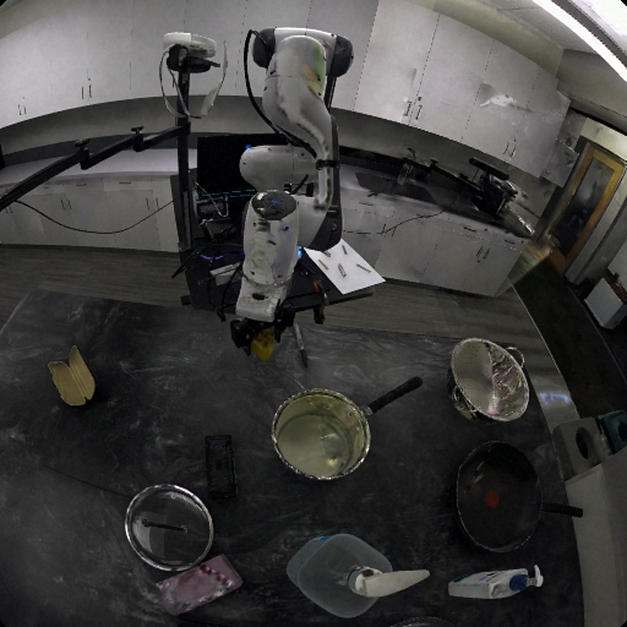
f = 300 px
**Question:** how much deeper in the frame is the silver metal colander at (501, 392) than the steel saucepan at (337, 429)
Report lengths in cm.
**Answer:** That's about 9.3 cm.

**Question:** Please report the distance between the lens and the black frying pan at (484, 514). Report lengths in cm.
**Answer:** Maybe 49.4 cm.

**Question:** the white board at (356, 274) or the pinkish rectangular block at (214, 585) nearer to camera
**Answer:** It looks like the pinkish rectangular block is nearer.

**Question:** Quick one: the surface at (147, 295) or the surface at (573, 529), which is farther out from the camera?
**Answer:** I think the surface at (147, 295).

